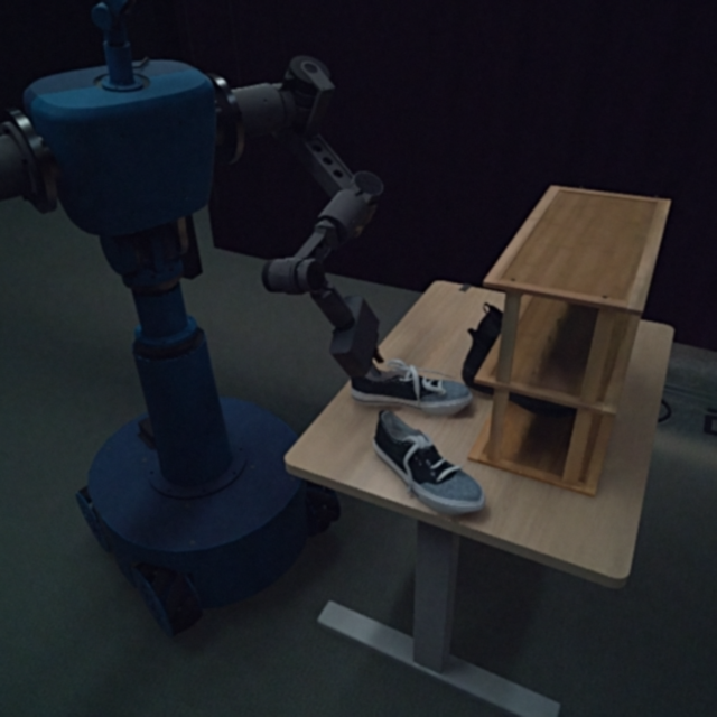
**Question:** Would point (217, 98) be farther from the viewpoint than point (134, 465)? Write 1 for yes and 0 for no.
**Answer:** 0

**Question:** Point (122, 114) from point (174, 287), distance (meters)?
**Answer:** Point (122, 114) and point (174, 287) are 0.43 metres apart.

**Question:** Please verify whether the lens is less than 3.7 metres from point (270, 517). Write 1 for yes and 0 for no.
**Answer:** 1

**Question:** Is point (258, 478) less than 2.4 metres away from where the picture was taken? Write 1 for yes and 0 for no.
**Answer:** 1

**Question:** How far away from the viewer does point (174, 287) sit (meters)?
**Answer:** Measured from the camera, point (174, 287) is 1.37 metres away.

